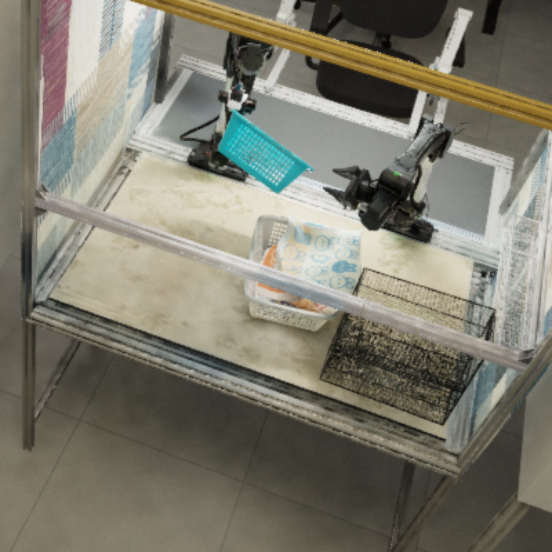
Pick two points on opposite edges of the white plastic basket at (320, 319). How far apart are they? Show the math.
Physical span: about 22.8 cm
Edges: (245, 295), (324, 323)
Span in the image = sqrt((324 - 245)^2 + (323 - 295)^2) = 84 px
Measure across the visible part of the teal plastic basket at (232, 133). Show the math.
Physical span: about 21.7 cm
Edges: (225, 129), (294, 180)
Span in the image = sqrt((294 - 225)^2 + (180 - 129)^2) = 86 px
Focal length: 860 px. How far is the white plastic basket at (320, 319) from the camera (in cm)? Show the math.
Depth = focal length * physical span / span in the image = 860 * 22.8 / 84 = 233.4 cm
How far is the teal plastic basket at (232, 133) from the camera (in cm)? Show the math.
Depth = focal length * physical span / span in the image = 860 * 21.7 / 86 = 217.0 cm
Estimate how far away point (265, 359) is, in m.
2.269
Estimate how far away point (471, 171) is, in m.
2.933
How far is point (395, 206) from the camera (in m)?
2.207
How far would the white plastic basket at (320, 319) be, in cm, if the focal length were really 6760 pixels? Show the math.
Depth = focal length * physical span / span in the image = 6760 * 22.8 / 84 = 1834.9 cm
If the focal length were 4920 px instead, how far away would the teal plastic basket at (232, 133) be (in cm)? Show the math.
Depth = focal length * physical span / span in the image = 4920 * 21.7 / 86 = 1241.4 cm
